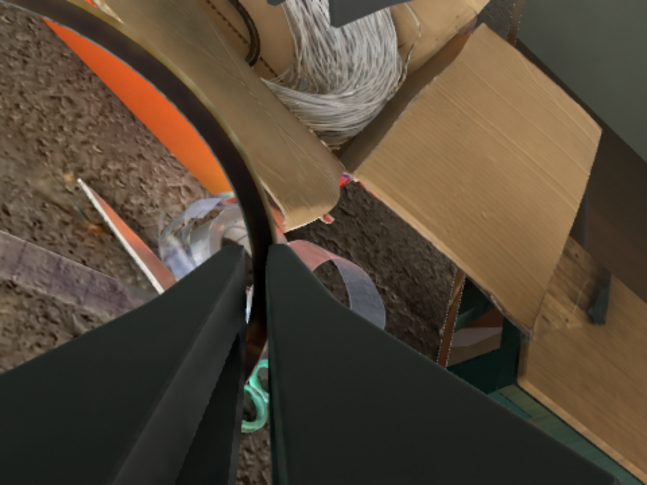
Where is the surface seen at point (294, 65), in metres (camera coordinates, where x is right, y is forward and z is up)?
(-0.025, 0.598, 0.150)

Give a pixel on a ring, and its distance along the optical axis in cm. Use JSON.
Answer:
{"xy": [89, 18], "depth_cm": 8.7}

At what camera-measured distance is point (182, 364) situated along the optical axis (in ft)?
0.191

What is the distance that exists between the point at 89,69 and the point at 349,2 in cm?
26.3

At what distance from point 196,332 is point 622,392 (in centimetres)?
118.3

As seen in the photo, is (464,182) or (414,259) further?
(414,259)

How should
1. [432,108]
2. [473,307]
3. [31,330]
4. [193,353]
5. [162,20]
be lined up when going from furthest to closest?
[473,307]
[432,108]
[31,330]
[162,20]
[193,353]

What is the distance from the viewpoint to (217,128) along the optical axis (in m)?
0.096

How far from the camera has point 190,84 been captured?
93 mm

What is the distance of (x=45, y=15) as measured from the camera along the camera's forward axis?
8.6 centimetres

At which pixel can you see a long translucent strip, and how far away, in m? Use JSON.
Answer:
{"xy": [41, 267], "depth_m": 0.378}

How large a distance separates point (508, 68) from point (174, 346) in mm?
588

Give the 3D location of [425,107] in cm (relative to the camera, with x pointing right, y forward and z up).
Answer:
(7.2, 50.9, 9.7)

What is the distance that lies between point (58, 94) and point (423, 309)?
314mm

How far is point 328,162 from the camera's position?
15.25 inches

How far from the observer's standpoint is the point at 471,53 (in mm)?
579

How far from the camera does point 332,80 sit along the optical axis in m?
0.571

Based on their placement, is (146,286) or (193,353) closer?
(193,353)

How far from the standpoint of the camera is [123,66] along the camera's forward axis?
442 mm
